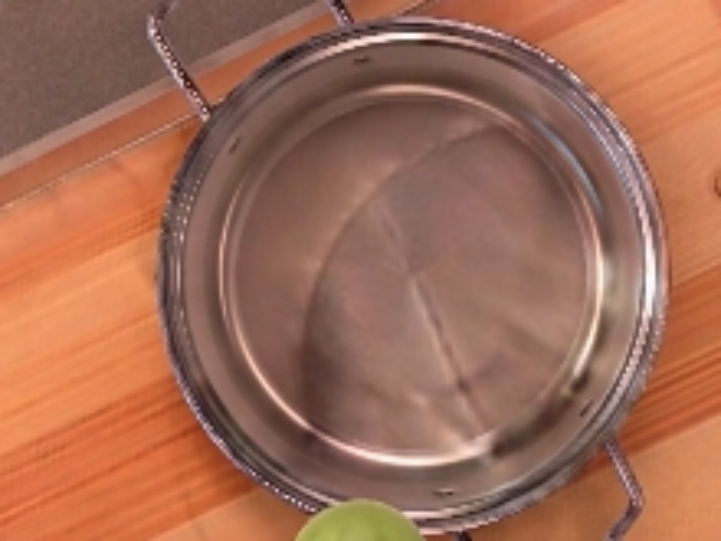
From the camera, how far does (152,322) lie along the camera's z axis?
246mm

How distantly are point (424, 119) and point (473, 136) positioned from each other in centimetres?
1.1

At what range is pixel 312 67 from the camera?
0.719 feet

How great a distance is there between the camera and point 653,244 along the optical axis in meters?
0.213

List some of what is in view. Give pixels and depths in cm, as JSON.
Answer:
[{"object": "metal pan", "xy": [476, 188], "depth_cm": 24.1}]

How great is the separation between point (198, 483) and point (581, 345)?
0.290 ft

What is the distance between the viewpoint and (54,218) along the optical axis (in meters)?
0.248

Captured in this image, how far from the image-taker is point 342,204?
24.2 cm

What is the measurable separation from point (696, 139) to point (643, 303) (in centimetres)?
4.7

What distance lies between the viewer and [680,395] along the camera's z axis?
23.9 centimetres

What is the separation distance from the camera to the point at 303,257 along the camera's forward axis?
24.3 centimetres

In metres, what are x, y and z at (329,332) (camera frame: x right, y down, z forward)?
(-0.006, 0.013, 0.242)

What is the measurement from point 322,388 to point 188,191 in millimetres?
53

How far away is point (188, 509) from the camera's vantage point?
9.64 inches

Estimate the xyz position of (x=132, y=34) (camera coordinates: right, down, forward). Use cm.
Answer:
(-15.2, -15.8, 77.2)
